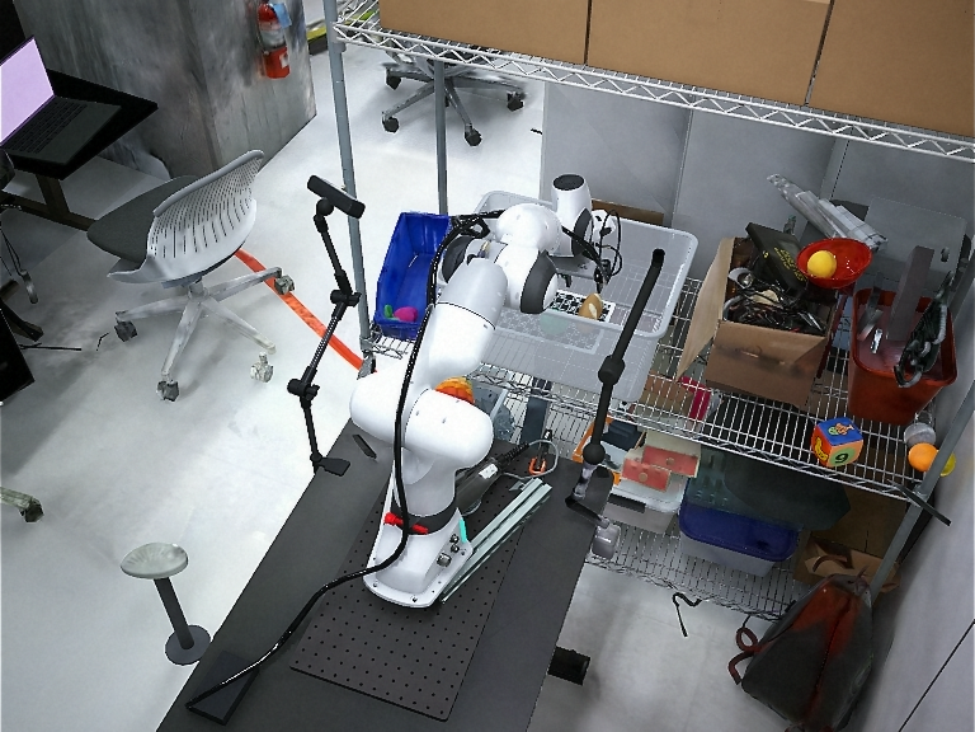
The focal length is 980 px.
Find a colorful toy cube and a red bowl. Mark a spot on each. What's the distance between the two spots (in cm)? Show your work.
Colorful toy cube: pixel (834, 451), depth ≈ 210.7 cm
Red bowl: pixel (853, 258), depth ≈ 219.2 cm
Difference across the image ≈ 43.0 cm
Depth difference = 219.2 − 210.7 = 8.5 cm
Distance = √(difference across the image² + depth difference²) = √(43.0² + 8.5²) = 43.8 cm
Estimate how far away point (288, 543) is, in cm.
195.8
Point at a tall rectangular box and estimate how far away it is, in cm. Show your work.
Pixel: (905, 296)
Opposite edges: (892, 340), (924, 246)
Size in pixels = √((924 − 892)² + (340 − 246)²) = 99 px
Real size ≈ 21.1 cm
Depth = focal length × real size ÷ size in pixels = 980 × 21.1 ÷ 99 = 208.9 cm
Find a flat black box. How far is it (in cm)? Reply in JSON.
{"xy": [781, 257], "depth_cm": 222.3}
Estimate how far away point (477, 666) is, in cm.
176.8
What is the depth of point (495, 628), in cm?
182.3
